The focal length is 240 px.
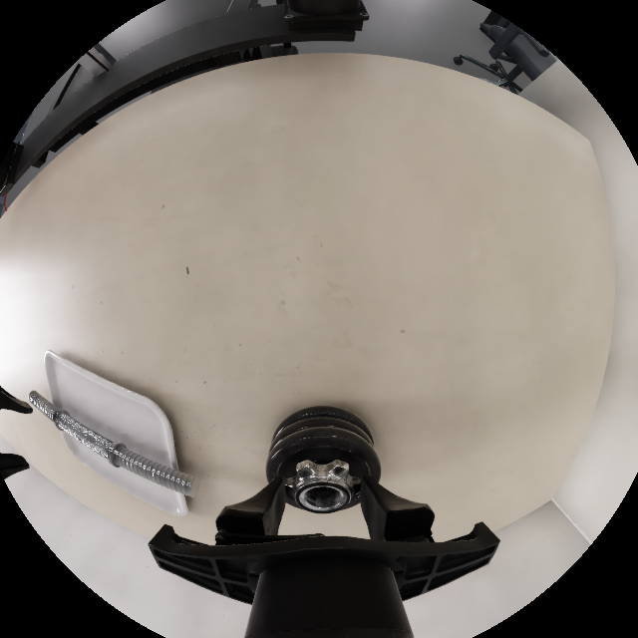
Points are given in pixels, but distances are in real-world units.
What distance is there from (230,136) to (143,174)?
0.327 feet

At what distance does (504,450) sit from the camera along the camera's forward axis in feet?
0.69

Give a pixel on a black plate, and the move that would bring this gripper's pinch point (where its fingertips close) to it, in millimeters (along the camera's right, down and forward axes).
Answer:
(359, 423), offset (31, -37, 41)

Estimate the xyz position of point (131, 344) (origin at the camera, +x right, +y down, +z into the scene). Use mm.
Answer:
(-190, 26, 194)

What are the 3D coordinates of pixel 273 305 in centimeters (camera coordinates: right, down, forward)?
(-3.5, -1.0, 18.8)

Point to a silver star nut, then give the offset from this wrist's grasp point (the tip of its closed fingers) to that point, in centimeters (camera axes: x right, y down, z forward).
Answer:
(312, 479), offset (-0.7, -1.9, -1.2)

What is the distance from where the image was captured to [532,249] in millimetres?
177

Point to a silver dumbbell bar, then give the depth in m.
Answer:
[185,481], 0.181 m

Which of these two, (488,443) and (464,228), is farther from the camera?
(488,443)

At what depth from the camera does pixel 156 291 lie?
0.19m

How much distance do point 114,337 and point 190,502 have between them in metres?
0.23

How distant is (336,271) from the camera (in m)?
0.18

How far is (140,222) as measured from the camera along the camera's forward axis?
6.98 inches

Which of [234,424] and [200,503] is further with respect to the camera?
[200,503]

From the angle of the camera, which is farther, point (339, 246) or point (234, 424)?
point (234, 424)

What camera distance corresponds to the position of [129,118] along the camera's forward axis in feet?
0.51

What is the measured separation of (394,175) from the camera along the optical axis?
0.563ft

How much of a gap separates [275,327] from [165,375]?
4.82 inches

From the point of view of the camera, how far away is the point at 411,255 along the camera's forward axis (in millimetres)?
181

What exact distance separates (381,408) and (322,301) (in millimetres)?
106
